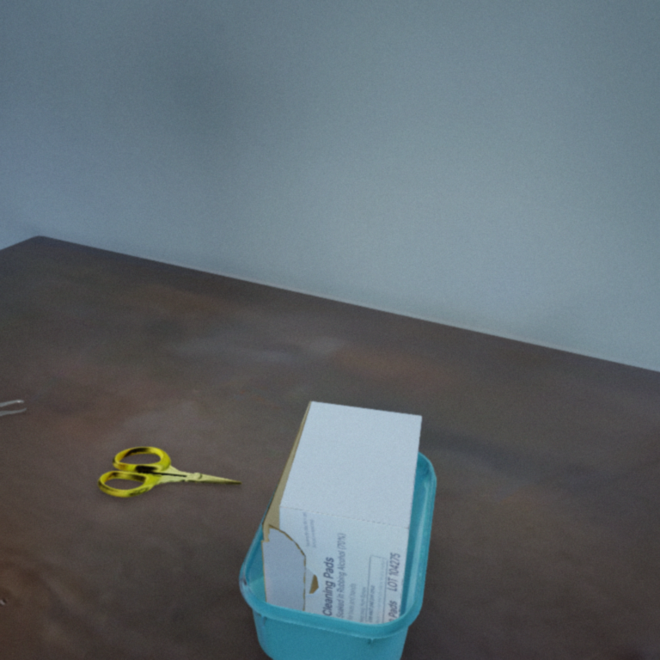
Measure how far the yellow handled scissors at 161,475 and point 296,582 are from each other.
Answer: 187mm
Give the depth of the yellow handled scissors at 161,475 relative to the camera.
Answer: 466mm
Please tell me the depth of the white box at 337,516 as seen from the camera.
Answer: 299mm
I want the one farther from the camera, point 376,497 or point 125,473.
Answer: Point 125,473
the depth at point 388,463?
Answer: 332mm
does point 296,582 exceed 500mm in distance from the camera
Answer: No
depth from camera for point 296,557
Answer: 306mm
